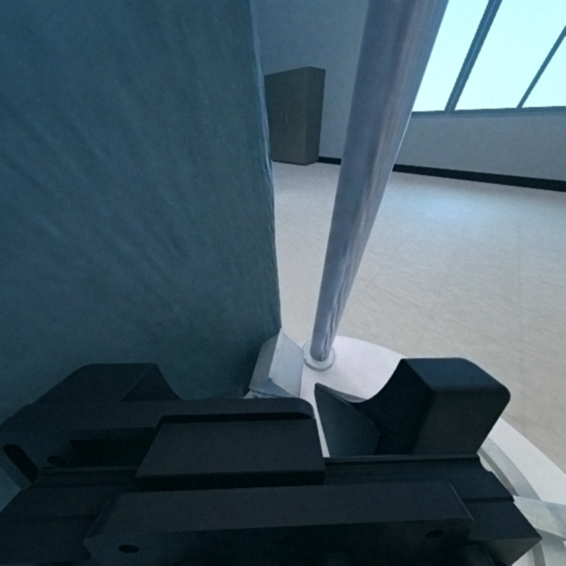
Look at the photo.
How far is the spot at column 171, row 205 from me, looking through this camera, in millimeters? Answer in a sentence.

The z-distance from the camera to the spot at column 171, row 205 is 70 mm.

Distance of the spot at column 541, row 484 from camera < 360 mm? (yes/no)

Yes.

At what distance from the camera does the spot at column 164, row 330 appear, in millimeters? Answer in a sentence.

From the viewpoint of this photo, the spot at column 164, row 330 is 92 mm away.

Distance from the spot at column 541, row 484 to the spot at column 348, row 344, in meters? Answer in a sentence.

The segment joining the spot at column 348, row 344 and the spot at column 541, row 484 has a length of 0.171 m.

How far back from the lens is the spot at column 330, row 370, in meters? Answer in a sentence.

The camera is separated from the spot at column 330, row 370 by 0.214 m.

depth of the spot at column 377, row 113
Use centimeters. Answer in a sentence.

The spot at column 377, row 113 has a depth from the camera of 6.9 cm.

